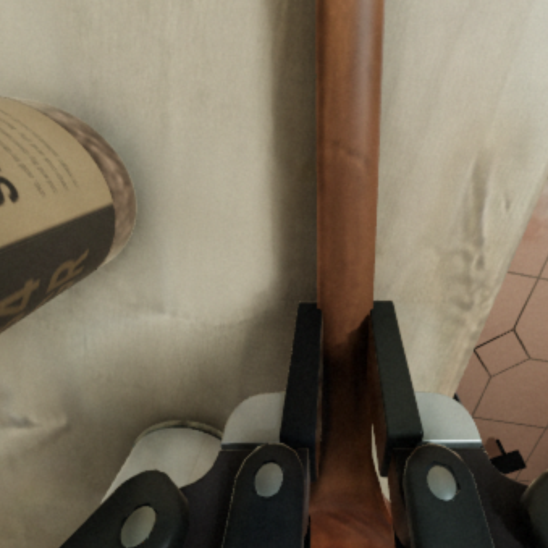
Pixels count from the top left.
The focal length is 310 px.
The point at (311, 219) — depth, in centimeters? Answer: Approximately 10.4 cm.
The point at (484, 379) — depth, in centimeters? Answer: Approximately 123.5 cm.
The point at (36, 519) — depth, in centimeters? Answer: Approximately 21.7 cm.
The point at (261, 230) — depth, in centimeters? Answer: Approximately 11.0 cm.
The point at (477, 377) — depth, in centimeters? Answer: Approximately 123.7 cm.
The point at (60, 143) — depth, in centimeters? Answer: Approximately 8.5 cm.
